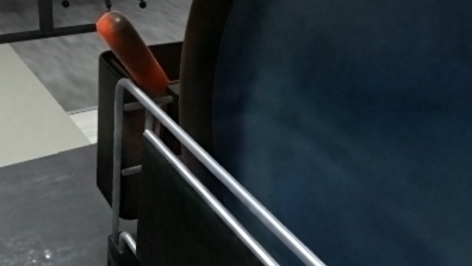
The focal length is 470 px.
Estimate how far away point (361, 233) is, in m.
0.170
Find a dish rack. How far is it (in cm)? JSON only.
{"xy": [199, 263], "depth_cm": 20.7}
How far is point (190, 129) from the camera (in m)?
0.229
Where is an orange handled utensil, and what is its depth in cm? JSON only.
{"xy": [128, 51], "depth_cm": 23.1}
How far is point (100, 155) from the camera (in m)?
0.325
